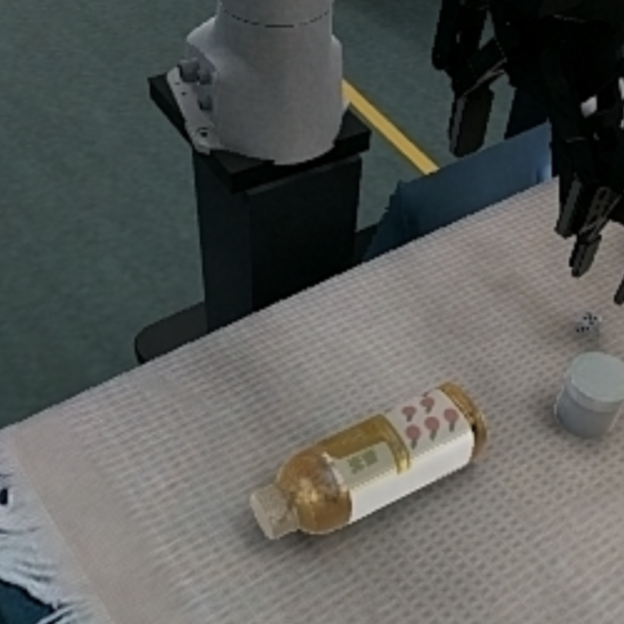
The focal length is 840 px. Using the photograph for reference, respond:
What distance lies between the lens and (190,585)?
56.9 cm

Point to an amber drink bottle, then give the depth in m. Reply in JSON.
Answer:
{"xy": [400, 460], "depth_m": 0.584}

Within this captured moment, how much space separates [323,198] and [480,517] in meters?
0.44

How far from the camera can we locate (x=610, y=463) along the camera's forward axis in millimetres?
654

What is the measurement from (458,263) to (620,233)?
181mm

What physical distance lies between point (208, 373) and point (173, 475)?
0.10 m

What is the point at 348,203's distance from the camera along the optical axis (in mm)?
968

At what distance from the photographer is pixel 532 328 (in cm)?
75.8

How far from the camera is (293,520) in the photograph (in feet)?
1.86

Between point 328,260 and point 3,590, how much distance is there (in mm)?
563

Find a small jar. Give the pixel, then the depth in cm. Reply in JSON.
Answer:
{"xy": [565, 413], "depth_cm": 66.6}

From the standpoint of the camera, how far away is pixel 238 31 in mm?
814

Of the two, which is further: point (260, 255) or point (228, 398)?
point (260, 255)

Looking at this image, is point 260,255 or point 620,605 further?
point 260,255

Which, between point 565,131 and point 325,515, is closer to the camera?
point 565,131

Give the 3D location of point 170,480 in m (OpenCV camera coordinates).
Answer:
(-0.107, 0.128, 0.629)

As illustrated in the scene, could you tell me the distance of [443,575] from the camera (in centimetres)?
58.0

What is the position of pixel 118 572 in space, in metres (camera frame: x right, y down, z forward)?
(-0.134, 0.182, 0.574)

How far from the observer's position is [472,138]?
0.50 meters
